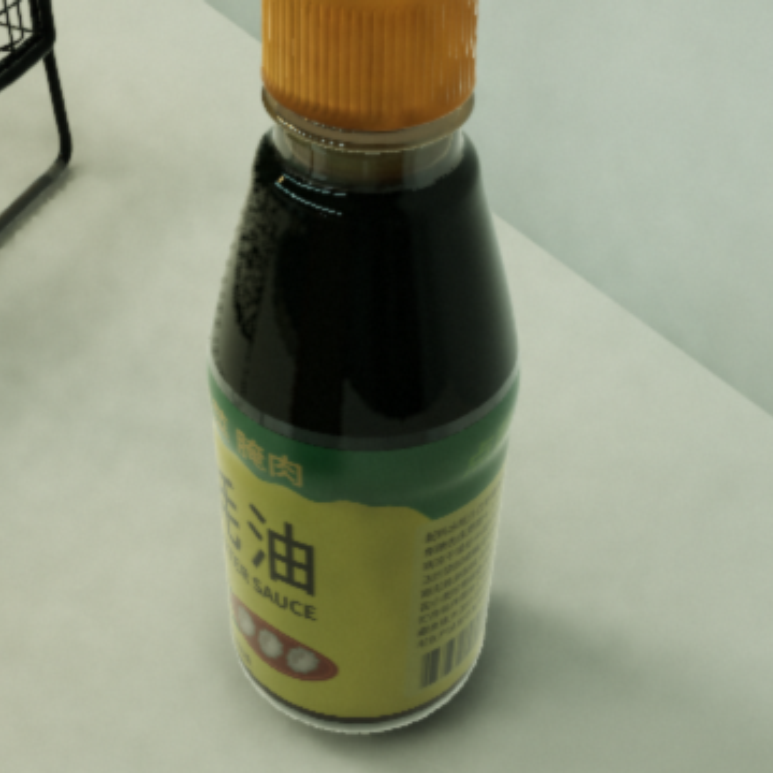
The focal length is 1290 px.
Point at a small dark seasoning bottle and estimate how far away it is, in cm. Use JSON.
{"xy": [361, 290], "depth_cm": 19.4}
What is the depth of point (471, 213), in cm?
19.7
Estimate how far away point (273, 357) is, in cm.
20.4
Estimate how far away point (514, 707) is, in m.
0.278
